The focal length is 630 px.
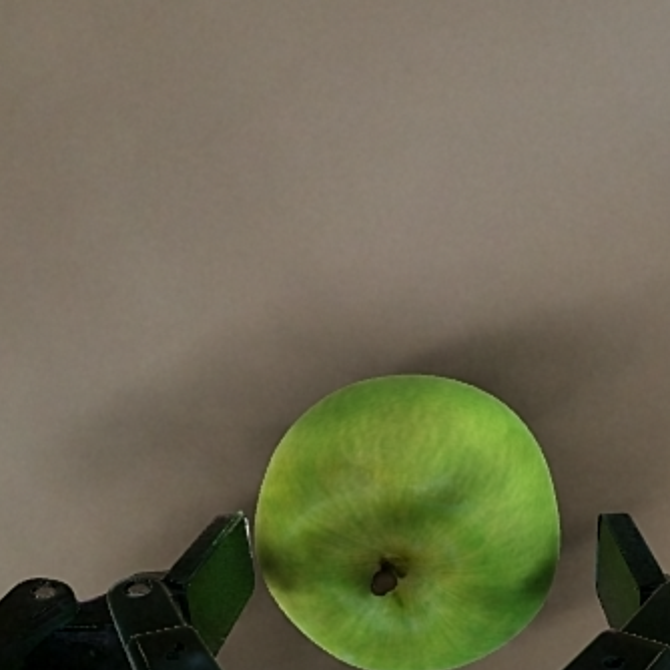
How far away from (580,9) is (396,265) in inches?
4.05

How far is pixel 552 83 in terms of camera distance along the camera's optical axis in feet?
0.571

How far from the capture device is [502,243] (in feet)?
0.606

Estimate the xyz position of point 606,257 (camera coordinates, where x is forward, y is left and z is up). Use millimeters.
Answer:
(178, -83, 24)

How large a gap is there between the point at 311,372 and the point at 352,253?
41 millimetres

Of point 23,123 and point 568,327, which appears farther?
point 23,123

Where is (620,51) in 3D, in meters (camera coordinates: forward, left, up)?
(0.167, -0.088, 0.090)

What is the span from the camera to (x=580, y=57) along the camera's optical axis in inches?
6.72

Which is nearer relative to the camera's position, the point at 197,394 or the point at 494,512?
the point at 494,512

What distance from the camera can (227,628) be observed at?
5.21 inches

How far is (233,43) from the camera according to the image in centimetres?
19.5

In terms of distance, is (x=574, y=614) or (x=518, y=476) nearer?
(x=518, y=476)

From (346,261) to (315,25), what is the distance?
0.260 ft

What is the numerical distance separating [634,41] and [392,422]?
0.141 m

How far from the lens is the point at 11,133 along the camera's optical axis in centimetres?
22.0

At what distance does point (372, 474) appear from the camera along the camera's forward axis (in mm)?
134

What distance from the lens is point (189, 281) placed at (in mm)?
209
